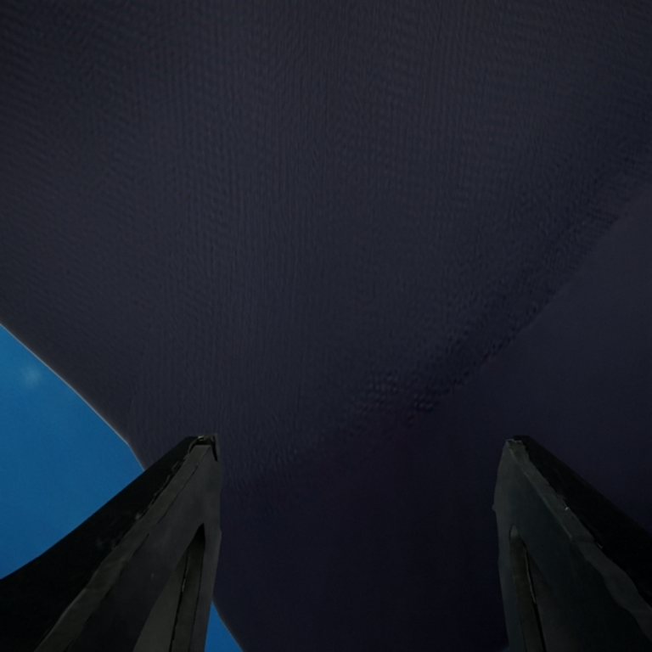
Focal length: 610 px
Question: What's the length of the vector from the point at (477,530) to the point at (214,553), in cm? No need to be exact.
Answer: 14 cm.

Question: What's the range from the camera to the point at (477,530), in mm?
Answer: 213 mm.

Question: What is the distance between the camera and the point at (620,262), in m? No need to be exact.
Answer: 0.21 m.

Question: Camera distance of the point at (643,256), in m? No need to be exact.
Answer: 0.21 m.

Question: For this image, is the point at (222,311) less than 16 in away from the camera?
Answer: Yep.

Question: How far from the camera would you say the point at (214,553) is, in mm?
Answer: 97 mm.

